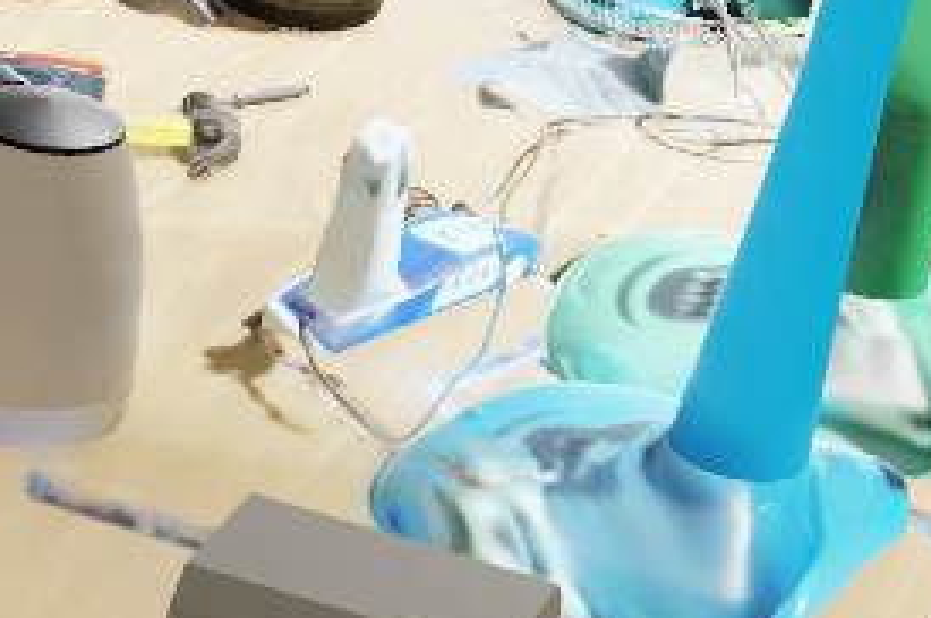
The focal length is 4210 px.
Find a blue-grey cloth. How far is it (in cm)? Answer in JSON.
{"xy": [596, 86], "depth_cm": 350.5}
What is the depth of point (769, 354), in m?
2.67
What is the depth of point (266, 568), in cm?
252.9
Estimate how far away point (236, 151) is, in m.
3.21
